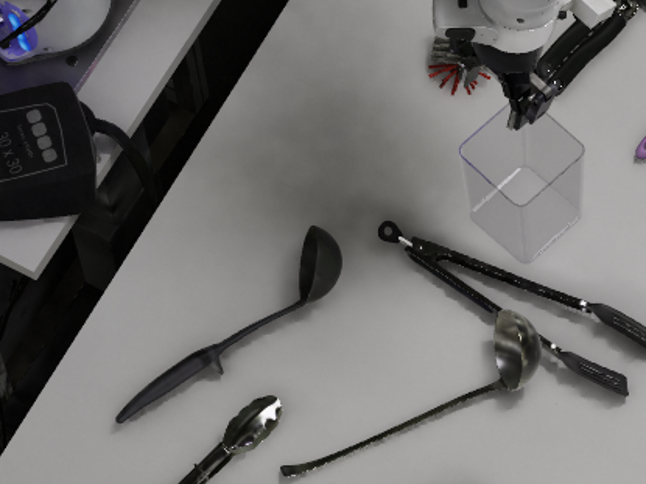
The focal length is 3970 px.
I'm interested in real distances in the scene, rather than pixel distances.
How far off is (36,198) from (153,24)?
11.04 inches

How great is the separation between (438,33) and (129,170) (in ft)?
3.035

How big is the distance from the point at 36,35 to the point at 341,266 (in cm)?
45.6

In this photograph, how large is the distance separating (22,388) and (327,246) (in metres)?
0.854

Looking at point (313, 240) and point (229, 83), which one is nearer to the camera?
point (313, 240)

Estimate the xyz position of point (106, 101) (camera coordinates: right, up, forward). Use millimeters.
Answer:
(-250, 162, 4586)

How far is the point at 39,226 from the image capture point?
4521 mm

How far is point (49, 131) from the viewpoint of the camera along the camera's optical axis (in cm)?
449.3

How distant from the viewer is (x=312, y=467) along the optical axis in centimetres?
438.6

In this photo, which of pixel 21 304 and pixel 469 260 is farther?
pixel 21 304

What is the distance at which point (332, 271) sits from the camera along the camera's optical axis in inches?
173.87

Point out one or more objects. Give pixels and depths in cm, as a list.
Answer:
- clear utensil holder (505,185): 451.9 cm
- dish brush (455,63): 456.8 cm
- black plastic ladle (318,242): 441.0 cm

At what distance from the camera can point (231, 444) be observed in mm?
4381

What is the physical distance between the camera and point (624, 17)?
4.585 meters

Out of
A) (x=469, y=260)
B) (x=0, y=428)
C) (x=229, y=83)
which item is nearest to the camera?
(x=469, y=260)

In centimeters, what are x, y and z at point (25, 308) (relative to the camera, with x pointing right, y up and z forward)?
(-38.7, -8.7, 516.7)

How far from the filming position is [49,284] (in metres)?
5.204

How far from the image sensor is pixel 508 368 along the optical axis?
4422mm
